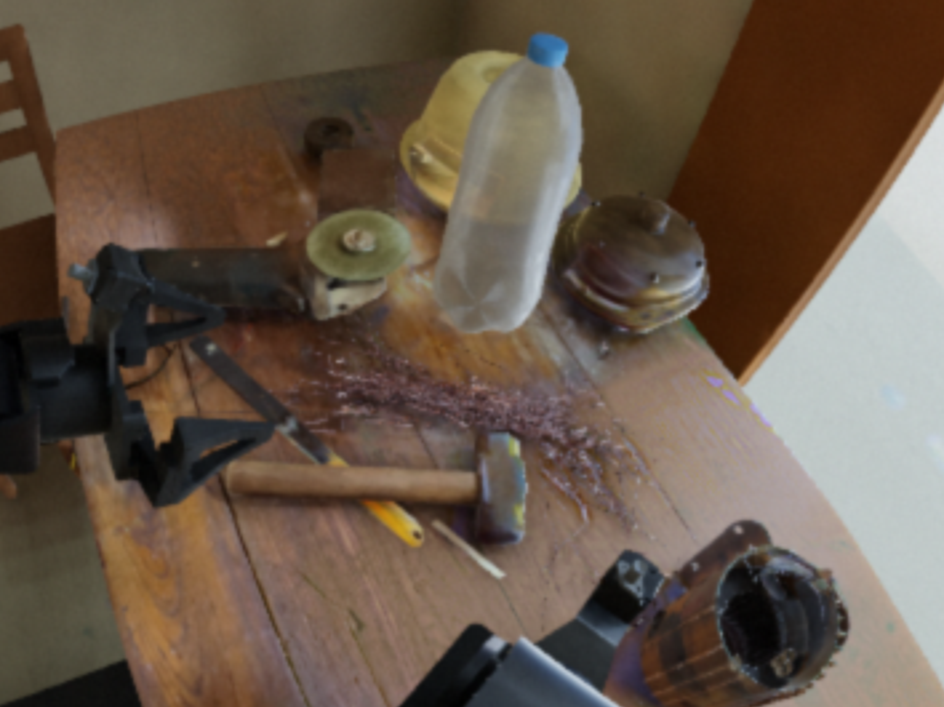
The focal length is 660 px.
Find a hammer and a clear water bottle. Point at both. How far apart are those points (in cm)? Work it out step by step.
Hammer: pixel (497, 452), depth ≈ 59.1 cm
Clear water bottle: pixel (513, 185), depth ≈ 54.3 cm
Gap in the image plane ≈ 22.9 cm
Depth gap = 59.1 - 54.3 = 4.8 cm
Straight-line distance = √(gap in the image plane² + depth gap²) = √(22.9² + 4.8²) = 23.4 cm
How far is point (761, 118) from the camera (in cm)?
82.8
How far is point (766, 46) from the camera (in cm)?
77.3
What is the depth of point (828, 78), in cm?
70.4
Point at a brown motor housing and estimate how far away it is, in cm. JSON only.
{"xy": [788, 601], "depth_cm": 46.6}
